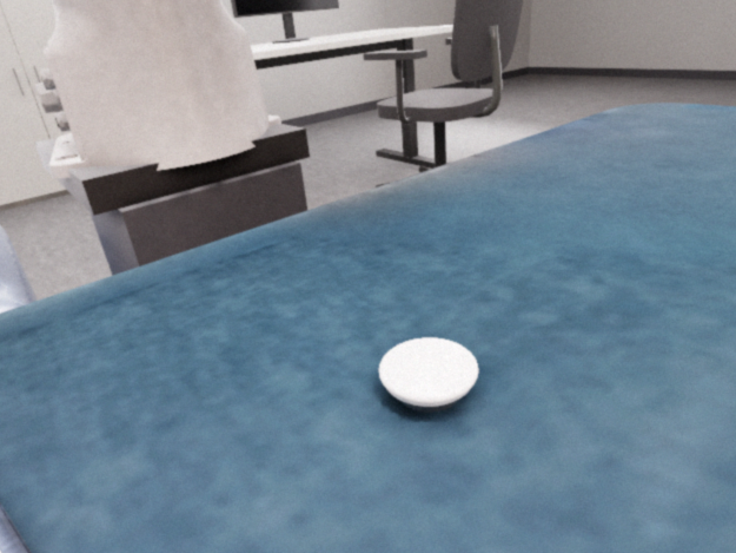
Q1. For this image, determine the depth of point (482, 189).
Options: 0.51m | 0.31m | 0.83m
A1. 0.31m

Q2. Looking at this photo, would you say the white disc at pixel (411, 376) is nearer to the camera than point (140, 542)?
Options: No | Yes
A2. No

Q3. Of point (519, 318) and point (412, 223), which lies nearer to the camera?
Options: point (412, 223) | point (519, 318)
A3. point (519, 318)

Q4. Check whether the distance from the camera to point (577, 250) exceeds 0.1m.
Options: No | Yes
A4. Yes

